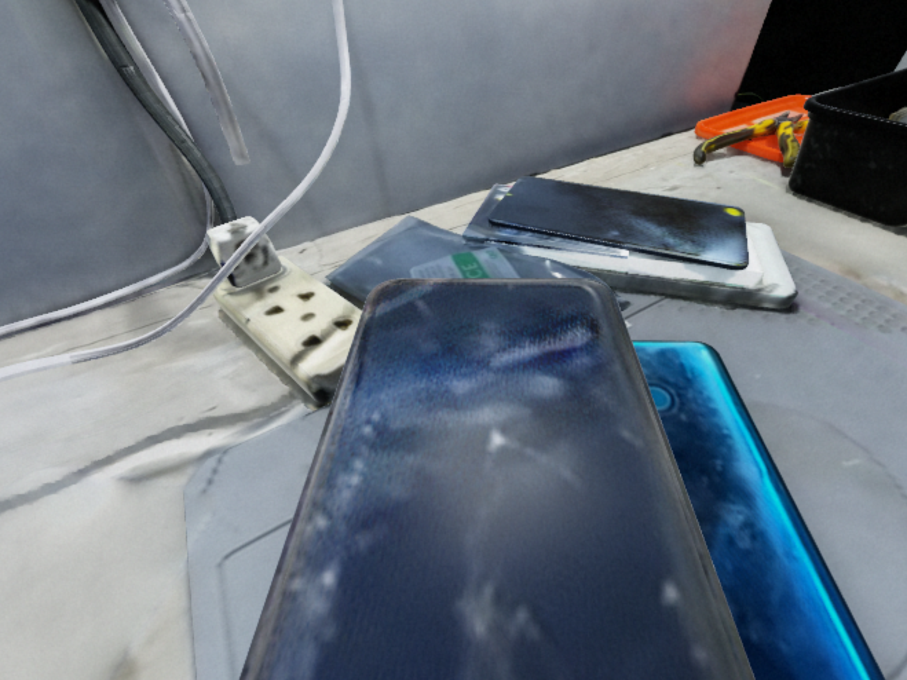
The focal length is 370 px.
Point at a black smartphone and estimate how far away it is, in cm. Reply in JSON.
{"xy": [564, 215], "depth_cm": 24.0}
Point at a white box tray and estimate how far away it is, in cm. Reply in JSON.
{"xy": [709, 273], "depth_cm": 21.0}
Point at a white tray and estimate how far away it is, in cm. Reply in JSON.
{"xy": [774, 278], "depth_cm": 21.3}
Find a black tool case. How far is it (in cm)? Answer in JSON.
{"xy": [855, 147], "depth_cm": 26.1}
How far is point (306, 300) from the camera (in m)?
0.21
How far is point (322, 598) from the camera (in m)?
0.07
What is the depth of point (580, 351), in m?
0.11
